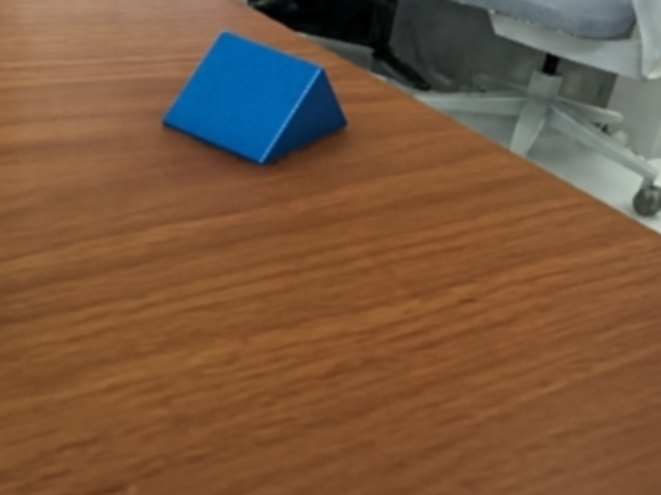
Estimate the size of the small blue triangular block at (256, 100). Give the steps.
True size: about 3.7 cm
Edge pixels: (192, 74), (331, 132)
Apparent size = sqrt((331 - 192)^2 + (132 - 74)^2) = 151 px
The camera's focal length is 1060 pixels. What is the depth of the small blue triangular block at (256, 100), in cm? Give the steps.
Distance from the camera = focal length * true size / apparent size = 1060 * 3.7 / 151 = 26.0 cm
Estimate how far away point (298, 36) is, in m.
0.334
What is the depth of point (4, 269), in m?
0.181
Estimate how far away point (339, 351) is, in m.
0.178
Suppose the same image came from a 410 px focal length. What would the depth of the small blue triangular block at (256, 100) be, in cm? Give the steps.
Distance from the camera = focal length * true size / apparent size = 410 * 3.7 / 151 = 10.0 cm
